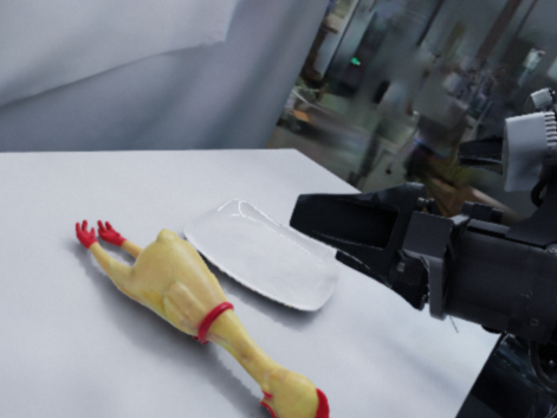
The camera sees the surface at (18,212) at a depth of 58.8 cm.
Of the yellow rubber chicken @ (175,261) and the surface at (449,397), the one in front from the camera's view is the yellow rubber chicken @ (175,261).
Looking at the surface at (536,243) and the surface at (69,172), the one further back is the surface at (69,172).
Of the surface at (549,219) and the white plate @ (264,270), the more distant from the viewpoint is the white plate @ (264,270).
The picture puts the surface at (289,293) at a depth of 68.7 cm.
